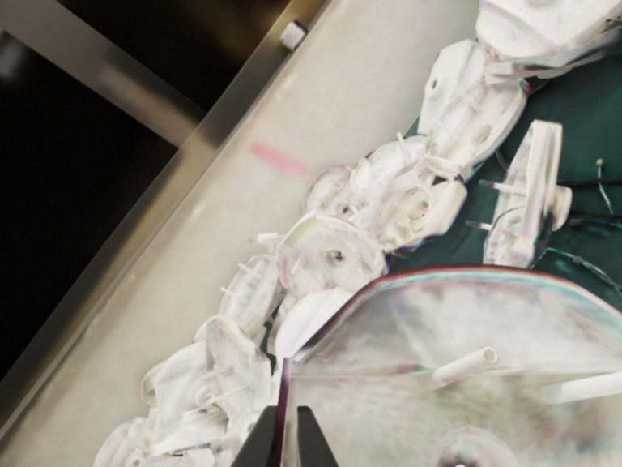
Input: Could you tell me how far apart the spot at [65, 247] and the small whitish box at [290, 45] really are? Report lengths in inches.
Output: Best guess: 18.2 inches.
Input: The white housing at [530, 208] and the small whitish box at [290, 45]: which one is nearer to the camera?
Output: The white housing is in front.
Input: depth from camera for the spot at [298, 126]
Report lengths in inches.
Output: Close to 21.5 inches.
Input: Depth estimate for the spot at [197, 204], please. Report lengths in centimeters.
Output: The camera is 54.3 centimeters from the spot at [197, 204].
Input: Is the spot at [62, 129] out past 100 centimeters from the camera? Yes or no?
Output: no
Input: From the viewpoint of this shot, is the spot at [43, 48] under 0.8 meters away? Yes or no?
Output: yes
